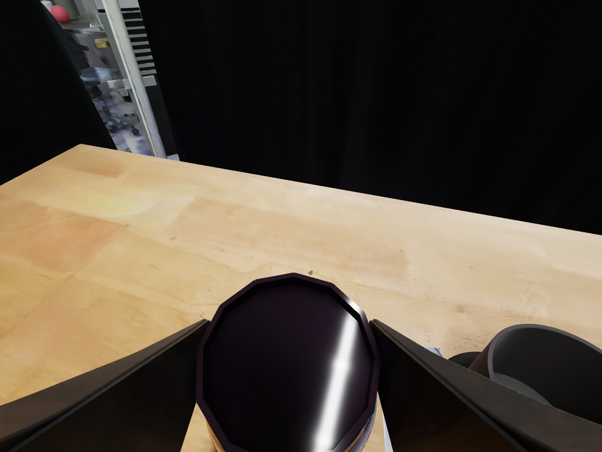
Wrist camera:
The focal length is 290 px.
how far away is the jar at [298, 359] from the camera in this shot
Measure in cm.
Seen from the camera, the jar at [298, 359] lies at a depth of 9.8 cm.

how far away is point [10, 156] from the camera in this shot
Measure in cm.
Seen from the camera, point [10, 156] lies at a depth of 44.9 cm.

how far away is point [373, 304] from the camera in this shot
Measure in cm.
Seen from the camera, point [373, 304] lies at a depth of 25.8 cm.

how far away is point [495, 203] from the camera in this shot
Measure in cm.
Seen from the camera, point [495, 203] lies at a depth of 62.8 cm.

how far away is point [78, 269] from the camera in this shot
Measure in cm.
Seen from the camera, point [78, 269] lies at a depth of 28.8 cm.

